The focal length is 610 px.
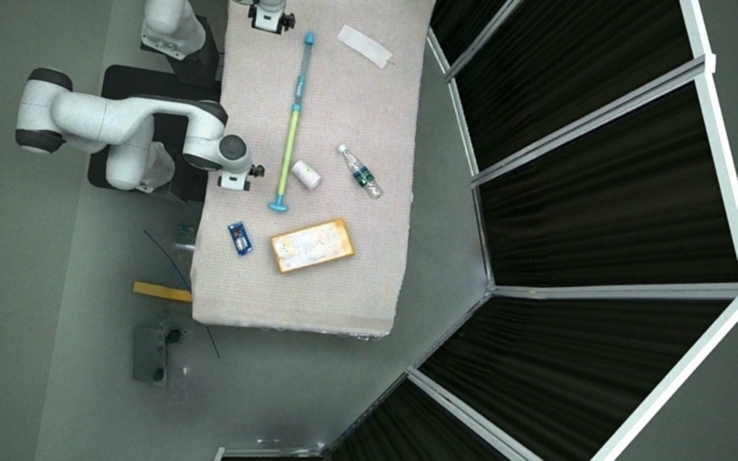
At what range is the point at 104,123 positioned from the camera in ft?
4.910

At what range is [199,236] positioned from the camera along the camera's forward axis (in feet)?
7.198

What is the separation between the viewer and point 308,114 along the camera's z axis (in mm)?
2279

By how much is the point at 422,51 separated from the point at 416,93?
16.7 cm

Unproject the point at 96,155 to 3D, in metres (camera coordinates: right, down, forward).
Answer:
(-1.203, -0.330, 2.712)

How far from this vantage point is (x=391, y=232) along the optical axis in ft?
7.493

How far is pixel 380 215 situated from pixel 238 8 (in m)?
0.933

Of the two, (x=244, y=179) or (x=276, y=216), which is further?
(x=276, y=216)

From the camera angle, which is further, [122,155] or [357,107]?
[357,107]

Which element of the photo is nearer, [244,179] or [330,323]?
[244,179]

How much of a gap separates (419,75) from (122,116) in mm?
1194

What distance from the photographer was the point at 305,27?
2304mm

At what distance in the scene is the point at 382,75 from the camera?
91.59 inches

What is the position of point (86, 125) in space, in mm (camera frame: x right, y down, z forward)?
(-683, -254, 1485)

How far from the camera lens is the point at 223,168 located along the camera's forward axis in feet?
5.687

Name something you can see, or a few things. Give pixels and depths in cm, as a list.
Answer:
- clear plastic bottle [370,188]: 222.9 cm
- dark grey rectangle [156,348]: 276.6 cm
- toy water gun [301,76]: 225.4 cm
- orange tissue pack [315,252]: 216.9 cm
- yellow strip [138,287]: 279.7 cm
- white paper tag [375,51]: 232.5 cm

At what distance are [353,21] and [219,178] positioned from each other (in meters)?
0.935

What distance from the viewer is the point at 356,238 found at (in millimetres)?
2265
